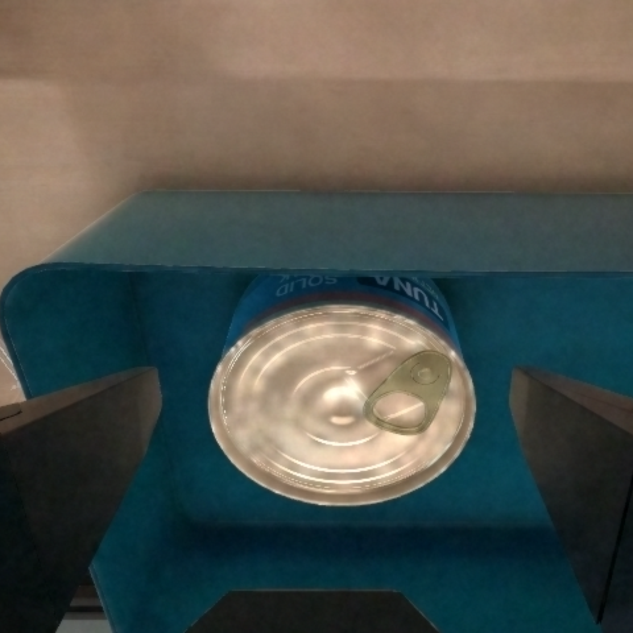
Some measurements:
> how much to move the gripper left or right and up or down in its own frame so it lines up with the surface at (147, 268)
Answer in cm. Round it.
4 centimeters to the left, 2 centimeters up
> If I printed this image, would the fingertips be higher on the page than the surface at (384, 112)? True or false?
false
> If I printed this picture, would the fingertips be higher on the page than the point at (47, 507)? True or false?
true
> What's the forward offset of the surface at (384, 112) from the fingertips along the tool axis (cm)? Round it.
8 centimeters
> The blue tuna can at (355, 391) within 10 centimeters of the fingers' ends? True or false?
true
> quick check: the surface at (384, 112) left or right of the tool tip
right
